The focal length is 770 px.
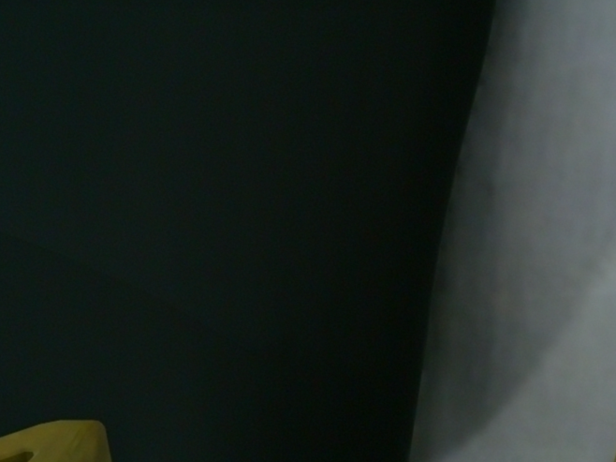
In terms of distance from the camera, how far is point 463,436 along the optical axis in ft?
0.432

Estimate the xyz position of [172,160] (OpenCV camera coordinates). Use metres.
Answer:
(-0.020, -0.010, 0.115)

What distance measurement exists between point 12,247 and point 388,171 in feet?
0.309

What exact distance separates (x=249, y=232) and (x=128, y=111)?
0.100 feet

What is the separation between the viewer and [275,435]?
0.339 feet

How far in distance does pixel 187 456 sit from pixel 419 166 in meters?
0.058

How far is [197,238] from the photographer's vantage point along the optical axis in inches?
4.50

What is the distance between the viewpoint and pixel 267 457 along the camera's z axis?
0.340 ft

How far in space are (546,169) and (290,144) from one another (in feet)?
0.128

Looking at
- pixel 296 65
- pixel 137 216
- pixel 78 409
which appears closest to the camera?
pixel 296 65

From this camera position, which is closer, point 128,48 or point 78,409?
point 128,48

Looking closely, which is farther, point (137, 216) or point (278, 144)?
point (137, 216)

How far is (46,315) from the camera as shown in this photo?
152mm

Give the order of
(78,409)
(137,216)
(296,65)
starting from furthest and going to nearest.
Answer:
(78,409)
(137,216)
(296,65)

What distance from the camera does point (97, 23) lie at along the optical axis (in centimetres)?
11.8

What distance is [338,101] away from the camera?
0.311 ft

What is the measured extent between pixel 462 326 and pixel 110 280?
0.061 metres

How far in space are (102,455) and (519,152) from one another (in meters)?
0.071

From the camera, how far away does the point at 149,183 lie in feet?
0.395

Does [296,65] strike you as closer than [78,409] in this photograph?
Yes

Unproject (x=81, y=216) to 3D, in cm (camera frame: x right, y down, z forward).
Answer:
(-4.0, -0.3, 13.7)

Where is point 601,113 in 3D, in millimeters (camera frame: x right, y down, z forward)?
(40, -16, 105)

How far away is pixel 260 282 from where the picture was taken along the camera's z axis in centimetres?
10.5
